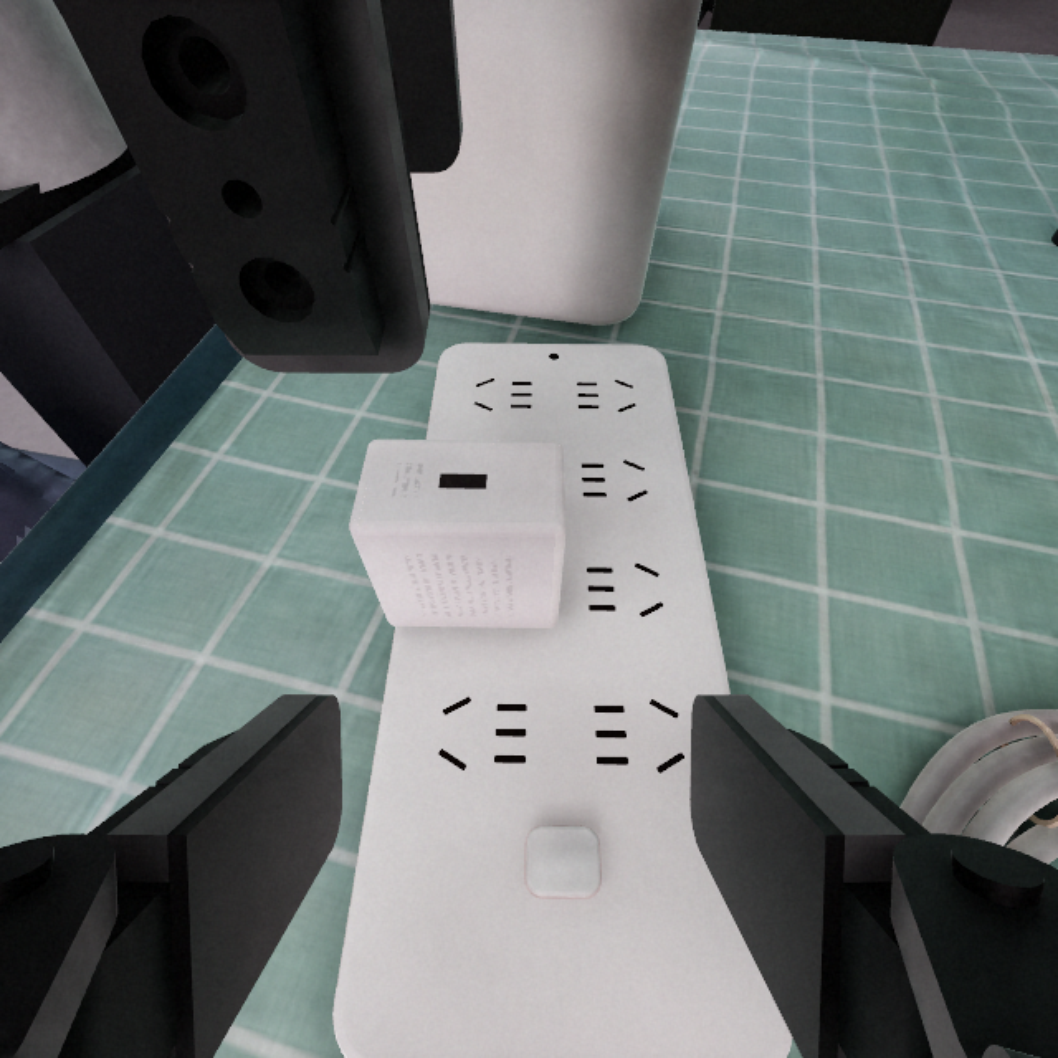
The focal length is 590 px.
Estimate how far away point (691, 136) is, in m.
0.425
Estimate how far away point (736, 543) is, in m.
0.214
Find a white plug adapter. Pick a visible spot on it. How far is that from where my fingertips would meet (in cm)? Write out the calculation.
Where the fingertips would meet: at (515, 771), depth ≈ 8.2 cm
White plug adapter: at (508, 546), depth ≈ 13.0 cm
Ahead = object depth - fingertip depth = 13.0 - 8.2 = 4.8 cm
Right of the fingertips ≈ -0.3 cm
Down from the fingertips ≈ -3.0 cm
Straight-line distance = √(ahead² + right² + down²) = √(4.8² + (-0.3)² + (-3.0)²) = 5.7 cm
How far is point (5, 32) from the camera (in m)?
0.316
